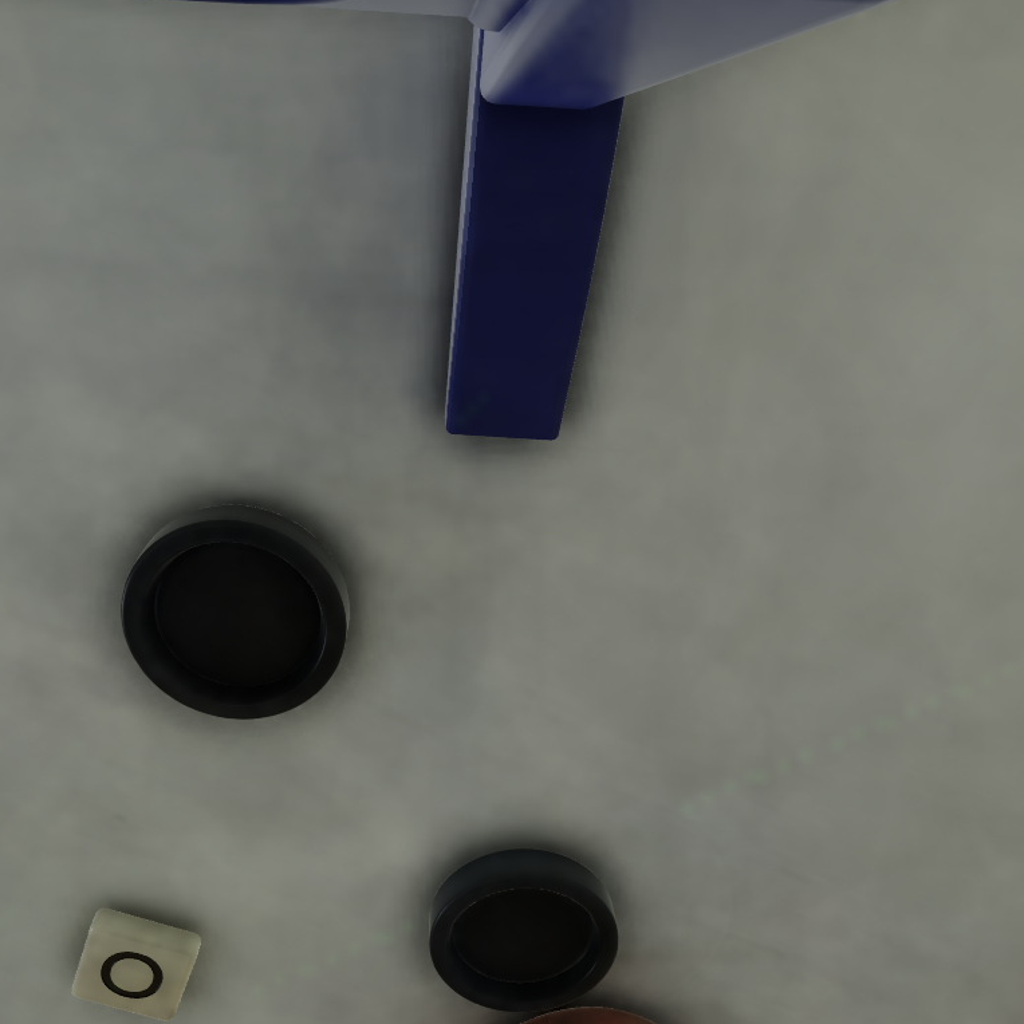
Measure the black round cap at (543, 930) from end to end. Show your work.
Real size ≈ 3.1 cm
Edges: (428, 930), (617, 930)
Size in pixels = 617 - 428 = 189 px
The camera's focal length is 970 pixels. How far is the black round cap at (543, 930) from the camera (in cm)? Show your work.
Distance from the camera = focal length × real size / size in pixels = 970 × 3.1 / 189 = 15.9 cm
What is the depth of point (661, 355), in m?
0.125
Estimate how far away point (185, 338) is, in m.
0.126
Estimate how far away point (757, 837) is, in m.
0.160
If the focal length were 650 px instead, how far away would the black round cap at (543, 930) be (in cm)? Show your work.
Distance from the camera = focal length × real size / size in pixels = 650 × 3.1 / 189 = 10.7 cm
